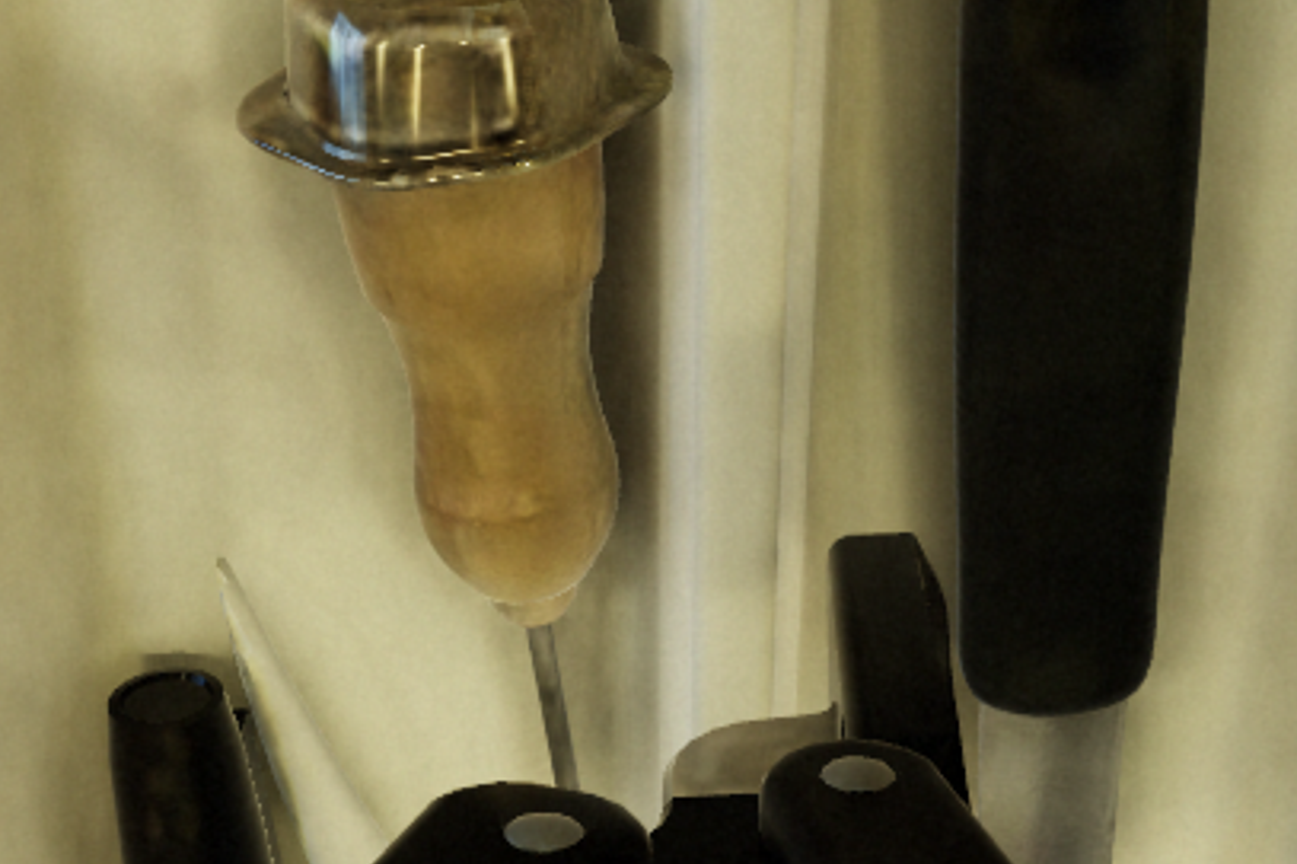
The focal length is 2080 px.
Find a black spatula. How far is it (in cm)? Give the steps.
Pixel: (1107, 250)
Edges: (953, 319), (1185, 327)
Size in the image = √((1185 - 953)² + (327 - 319)²) = 232 px
Physical size ≈ 2.8 cm
Depth = focal length · physical size / size in the image = 2080 · 2.8 / 232 = 25.1 cm
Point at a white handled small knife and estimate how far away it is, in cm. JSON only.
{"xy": [323, 808], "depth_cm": 29.2}
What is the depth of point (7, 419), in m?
0.254
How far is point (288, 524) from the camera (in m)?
0.277
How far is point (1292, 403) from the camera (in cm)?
27.0
